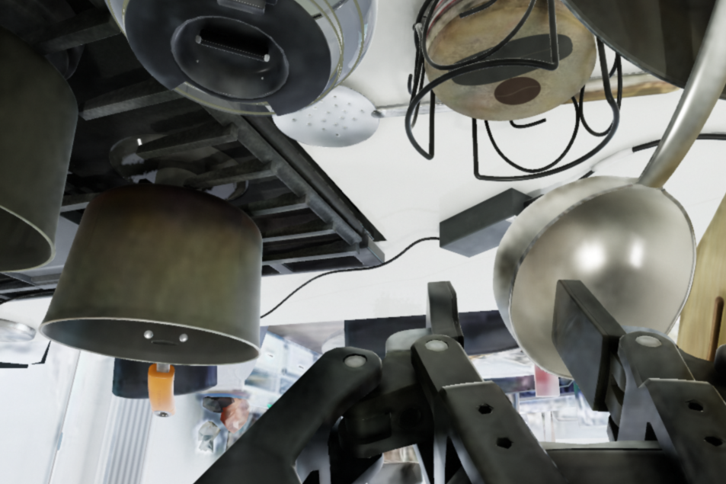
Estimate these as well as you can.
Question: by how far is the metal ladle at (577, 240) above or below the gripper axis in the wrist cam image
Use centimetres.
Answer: up 0.6

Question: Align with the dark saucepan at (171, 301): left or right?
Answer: left

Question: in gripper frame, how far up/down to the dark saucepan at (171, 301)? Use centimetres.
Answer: down 11.2

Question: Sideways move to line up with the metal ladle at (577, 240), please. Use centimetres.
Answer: right 4.0

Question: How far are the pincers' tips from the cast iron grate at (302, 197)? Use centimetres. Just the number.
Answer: 38.0

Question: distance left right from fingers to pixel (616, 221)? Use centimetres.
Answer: right 5.2

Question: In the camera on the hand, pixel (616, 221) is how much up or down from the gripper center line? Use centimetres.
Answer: up 1.5

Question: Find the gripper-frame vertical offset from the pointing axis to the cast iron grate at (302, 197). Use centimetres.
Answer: down 5.5

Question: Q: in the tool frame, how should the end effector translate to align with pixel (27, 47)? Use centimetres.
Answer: left 24.8, then up 7.7

